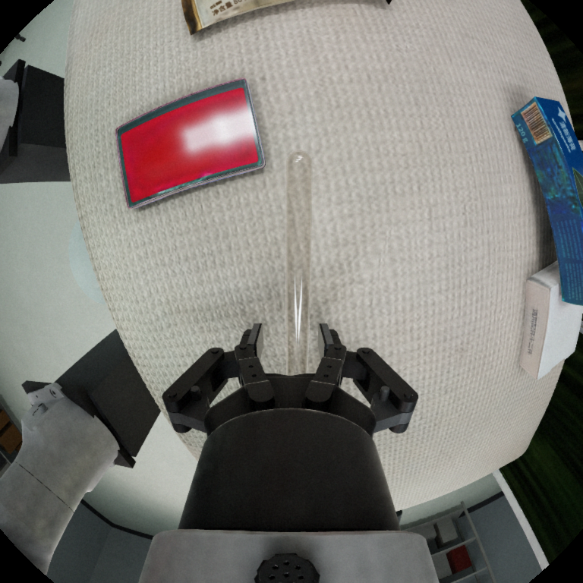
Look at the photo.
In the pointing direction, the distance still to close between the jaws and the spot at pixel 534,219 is 0.7 inches.
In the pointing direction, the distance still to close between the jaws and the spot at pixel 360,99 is 0.7 inches.
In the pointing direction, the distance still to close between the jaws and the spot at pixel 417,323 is 0.7 inches.
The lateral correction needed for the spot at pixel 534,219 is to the right.
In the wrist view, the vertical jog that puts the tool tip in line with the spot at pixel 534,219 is 4.6 inches up.
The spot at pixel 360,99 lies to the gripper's right.
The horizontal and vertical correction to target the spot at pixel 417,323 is 4.8 inches right and 0.0 inches up.
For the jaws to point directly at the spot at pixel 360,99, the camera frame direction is up.
